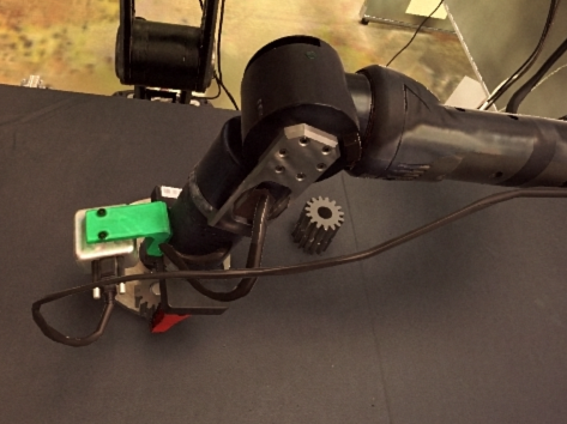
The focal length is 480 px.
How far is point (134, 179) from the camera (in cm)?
54.6
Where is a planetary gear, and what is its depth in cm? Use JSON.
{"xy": [314, 220], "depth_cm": 48.4}
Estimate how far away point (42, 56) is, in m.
1.963
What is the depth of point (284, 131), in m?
0.239
